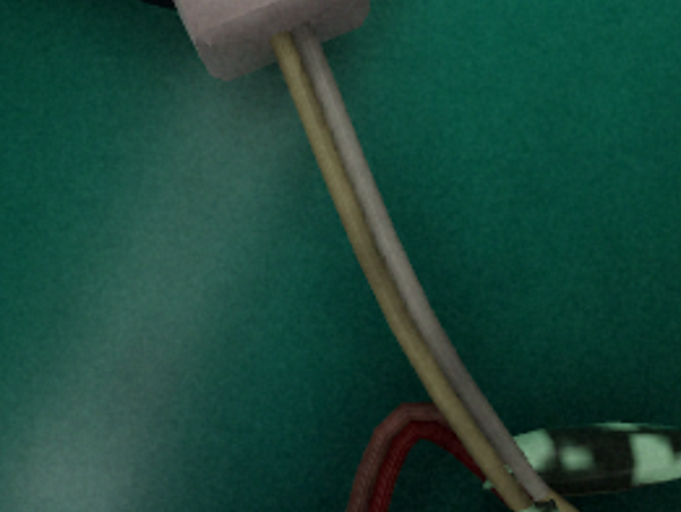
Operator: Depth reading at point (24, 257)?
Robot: 12.1 centimeters
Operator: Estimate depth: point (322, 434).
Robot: 12.2 centimeters
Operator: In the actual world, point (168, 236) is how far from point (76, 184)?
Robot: 1.3 centimeters
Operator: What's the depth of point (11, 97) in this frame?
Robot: 12.2 centimeters
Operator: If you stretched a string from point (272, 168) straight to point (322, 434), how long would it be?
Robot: 3.3 centimeters
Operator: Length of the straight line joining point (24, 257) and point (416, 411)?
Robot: 5.2 centimeters
